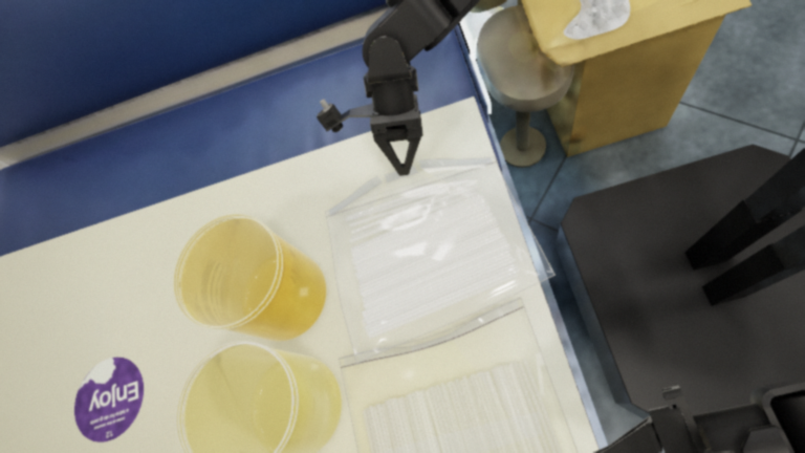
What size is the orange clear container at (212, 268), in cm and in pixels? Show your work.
Actual size ~ 20.5 cm
Edges: (177, 261), (326, 291)
Size in the image = sqrt((326 - 177)**2 + (291 - 261)**2) = 152 px
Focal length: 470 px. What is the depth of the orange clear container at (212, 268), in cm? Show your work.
Distance from the camera = focal length * actual size / size in the image = 470 * 20.5 / 152 = 63.4 cm
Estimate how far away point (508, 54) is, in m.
1.213
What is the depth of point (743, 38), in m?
1.642
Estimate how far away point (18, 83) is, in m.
1.185
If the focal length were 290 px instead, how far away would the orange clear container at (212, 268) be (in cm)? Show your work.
Distance from the camera = focal length * actual size / size in the image = 290 * 20.5 / 152 = 39.1 cm
